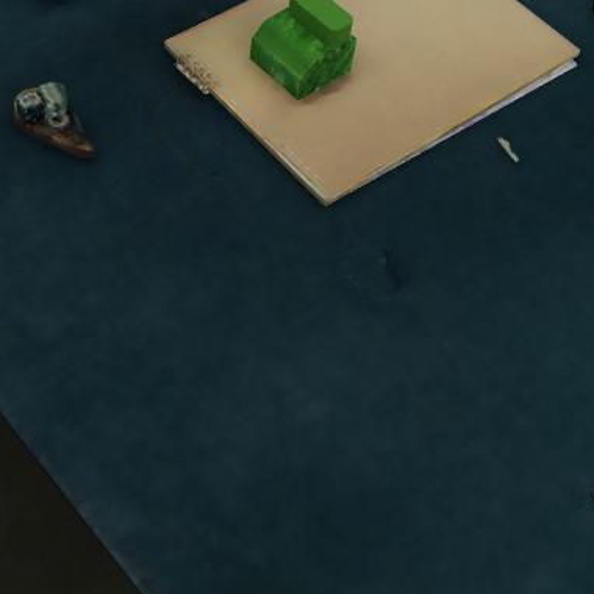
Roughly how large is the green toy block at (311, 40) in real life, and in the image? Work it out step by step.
True size ≈ 7.9 cm
Edge pixels: (275, 79), (342, 9)
Size in the image = √((342 − 275)² + (79 − 9)²) = 97 px
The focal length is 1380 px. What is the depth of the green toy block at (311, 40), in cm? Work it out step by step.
Distance from the camera = focal length × true size / size in the image = 1380 × 7.9 / 97 = 112.4 cm
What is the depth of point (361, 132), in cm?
112.3
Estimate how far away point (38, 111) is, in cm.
108.7
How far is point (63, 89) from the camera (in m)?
1.09
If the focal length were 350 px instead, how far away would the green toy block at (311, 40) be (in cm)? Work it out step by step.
Distance from the camera = focal length × true size / size in the image = 350 × 7.9 / 97 = 28.5 cm
